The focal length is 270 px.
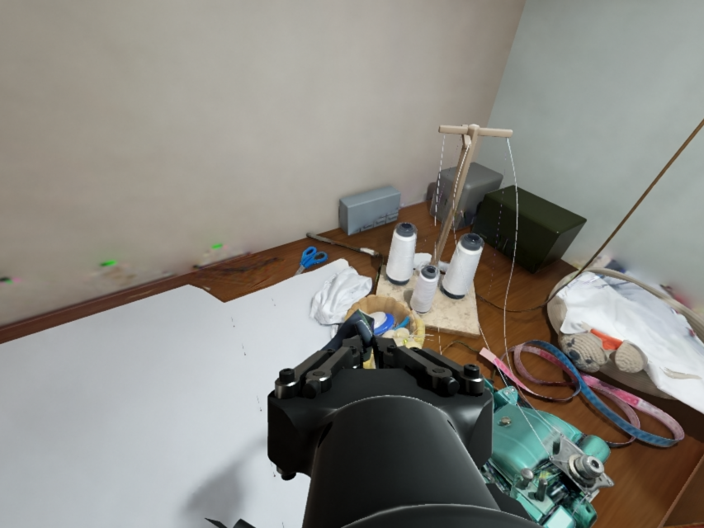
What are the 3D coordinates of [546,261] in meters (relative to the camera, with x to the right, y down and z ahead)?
(0.551, -0.004, 0.740)

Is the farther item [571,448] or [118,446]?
[118,446]

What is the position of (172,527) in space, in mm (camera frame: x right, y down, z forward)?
(-249, 368, 382)

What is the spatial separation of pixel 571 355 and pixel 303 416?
64.3cm

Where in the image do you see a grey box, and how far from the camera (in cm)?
(362,214), 86.8 cm

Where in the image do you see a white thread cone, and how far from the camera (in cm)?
(473,250), 57.0 cm

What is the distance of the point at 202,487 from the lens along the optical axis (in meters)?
0.41

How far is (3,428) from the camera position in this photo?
0.48m

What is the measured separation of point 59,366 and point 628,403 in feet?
3.65

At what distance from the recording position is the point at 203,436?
0.46m

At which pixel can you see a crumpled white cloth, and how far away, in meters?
(347, 287), 0.670 meters

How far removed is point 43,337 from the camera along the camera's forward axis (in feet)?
2.00

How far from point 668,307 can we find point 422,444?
81.1 centimetres

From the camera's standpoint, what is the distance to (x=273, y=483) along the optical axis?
1.363 ft

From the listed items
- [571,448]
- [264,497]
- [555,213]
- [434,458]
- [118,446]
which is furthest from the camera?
[555,213]

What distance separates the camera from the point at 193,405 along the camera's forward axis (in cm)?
50.1

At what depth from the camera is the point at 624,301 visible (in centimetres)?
55.2

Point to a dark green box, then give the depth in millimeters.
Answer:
[540, 232], 695 millimeters

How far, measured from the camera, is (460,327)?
60.5 centimetres

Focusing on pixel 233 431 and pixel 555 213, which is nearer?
pixel 233 431

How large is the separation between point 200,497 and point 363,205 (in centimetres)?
73.7
